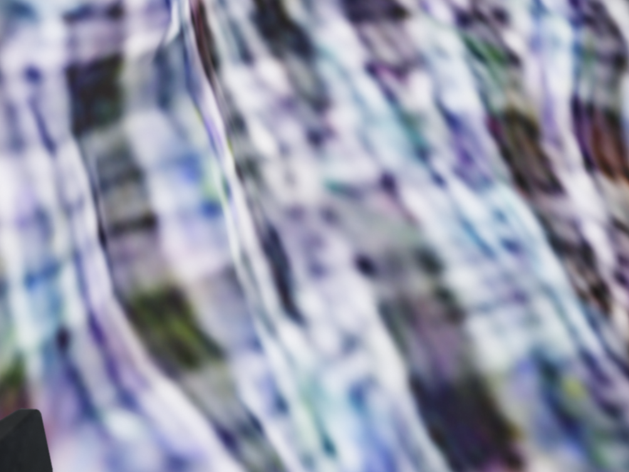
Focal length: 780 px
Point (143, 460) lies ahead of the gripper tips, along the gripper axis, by 32 mm.
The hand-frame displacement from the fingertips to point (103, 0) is 65 mm to the left, 38 mm up and 119 mm forward.
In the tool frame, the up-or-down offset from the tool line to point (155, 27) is 32 mm up.
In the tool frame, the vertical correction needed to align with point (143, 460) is 37 mm down.
